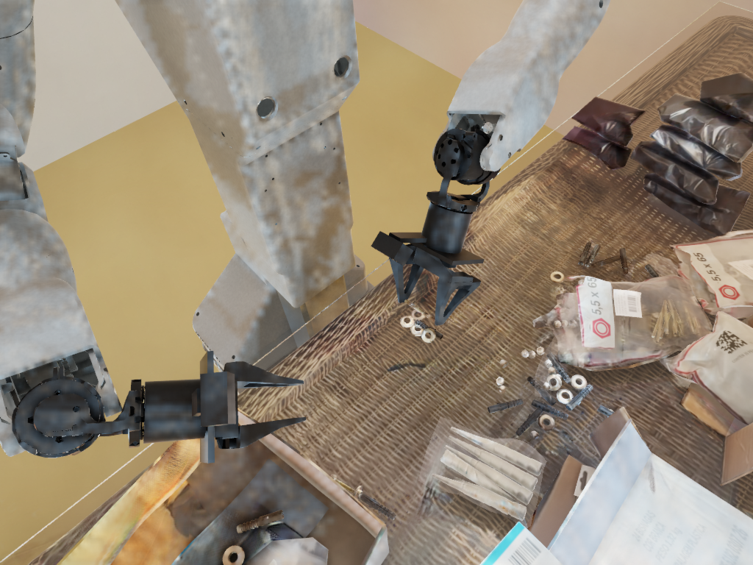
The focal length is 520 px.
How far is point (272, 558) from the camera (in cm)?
57.6
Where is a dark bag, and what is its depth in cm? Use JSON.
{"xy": [659, 154], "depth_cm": 94.3}
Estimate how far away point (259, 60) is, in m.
0.588
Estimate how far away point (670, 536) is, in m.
0.544
